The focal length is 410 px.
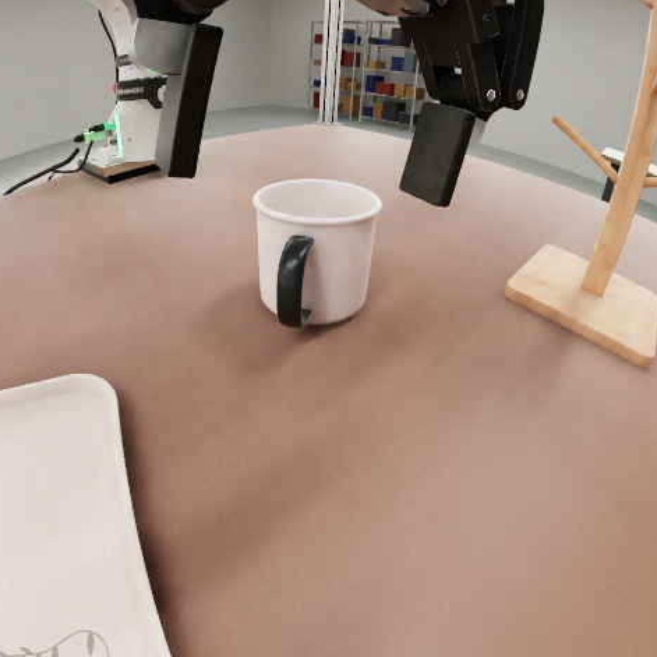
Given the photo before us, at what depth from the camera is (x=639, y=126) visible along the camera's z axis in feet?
0.83

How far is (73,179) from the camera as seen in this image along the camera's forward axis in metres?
0.64

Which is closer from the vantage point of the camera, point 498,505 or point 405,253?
point 498,505

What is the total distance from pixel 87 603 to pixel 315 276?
239 mm

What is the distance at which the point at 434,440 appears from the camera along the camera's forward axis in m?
0.23

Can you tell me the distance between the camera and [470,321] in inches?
12.91

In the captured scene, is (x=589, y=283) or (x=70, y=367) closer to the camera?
(x=70, y=367)

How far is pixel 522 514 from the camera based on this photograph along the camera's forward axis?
0.611 ft

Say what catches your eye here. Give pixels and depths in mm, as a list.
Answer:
- white tray [34, 611]: 119 mm
- wooden cup rack [617, 307]: 339 mm
- white cup [308, 230]: 258 mm

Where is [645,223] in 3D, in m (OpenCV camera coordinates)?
(0.664, -0.211, 0.652)

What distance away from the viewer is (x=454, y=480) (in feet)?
0.67

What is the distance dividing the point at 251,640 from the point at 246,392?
0.491 ft

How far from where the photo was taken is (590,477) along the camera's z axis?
20.2cm

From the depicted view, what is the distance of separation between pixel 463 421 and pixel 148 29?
246 millimetres

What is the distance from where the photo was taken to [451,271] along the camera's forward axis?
0.40m

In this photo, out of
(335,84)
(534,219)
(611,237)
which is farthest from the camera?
(335,84)

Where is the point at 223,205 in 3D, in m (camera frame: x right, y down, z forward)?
(-0.140, -0.163, 0.513)

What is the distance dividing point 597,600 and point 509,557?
0.185 ft
